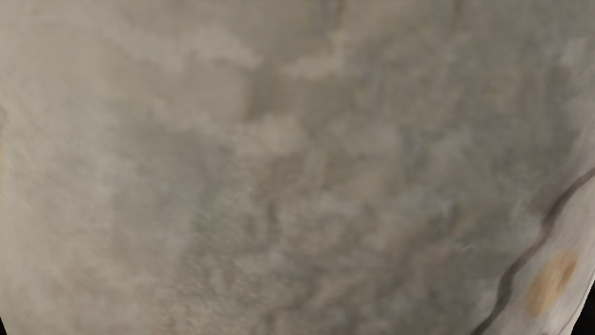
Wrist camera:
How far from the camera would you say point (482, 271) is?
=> Along the camera's viewing axis, point (482, 271) is 5.5 cm out.
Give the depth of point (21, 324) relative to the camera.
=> Seen from the camera, point (21, 324) lies at a depth of 7.1 cm.
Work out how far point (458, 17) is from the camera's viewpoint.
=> The distance between the lens and point (458, 17) is 4.0 cm.
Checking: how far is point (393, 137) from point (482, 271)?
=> The distance of point (393, 137) from point (482, 271) is about 1.7 cm.
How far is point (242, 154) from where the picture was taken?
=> By my estimate, point (242, 154) is 4.5 cm from the camera.
